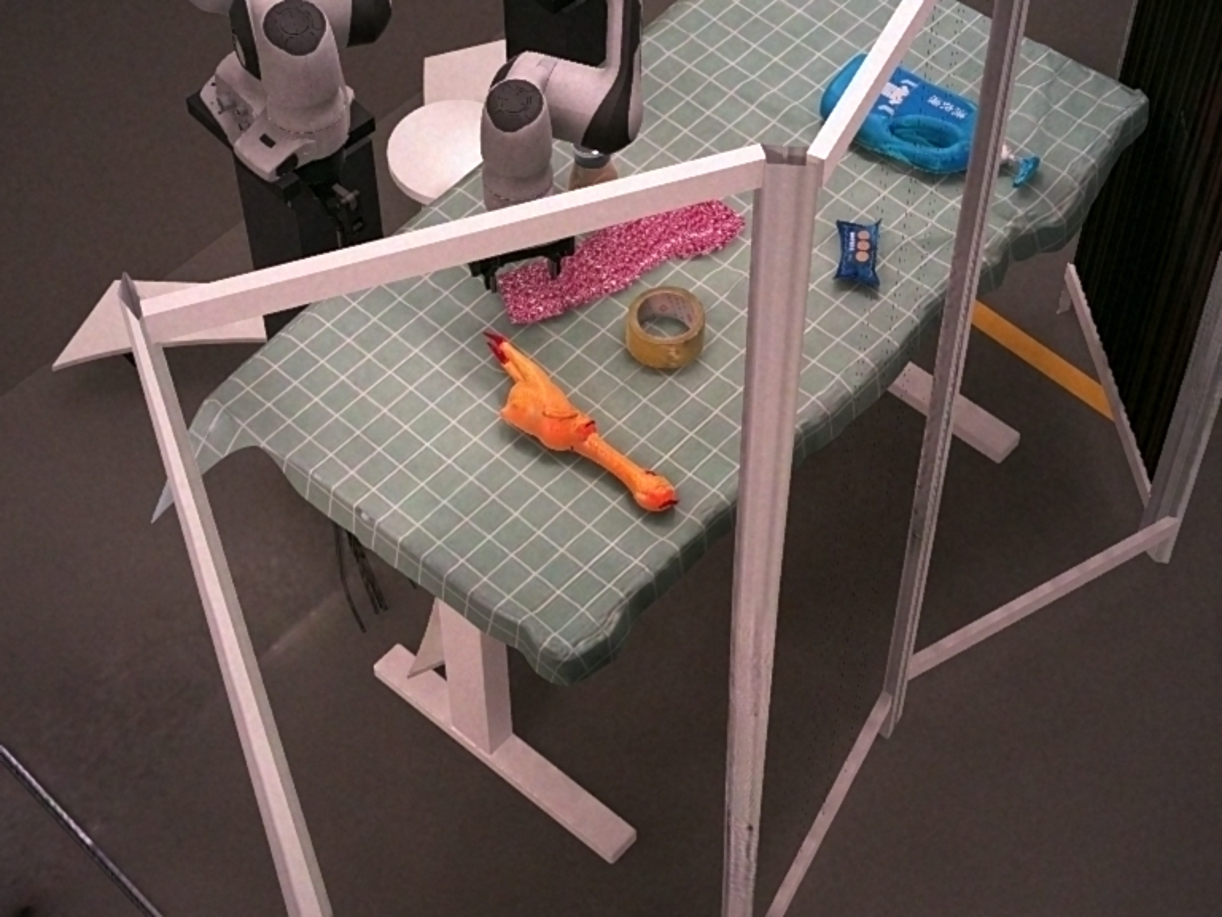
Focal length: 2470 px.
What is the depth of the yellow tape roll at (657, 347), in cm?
326.3
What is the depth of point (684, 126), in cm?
341.2
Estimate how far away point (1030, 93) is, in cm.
343.1
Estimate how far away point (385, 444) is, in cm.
309.7
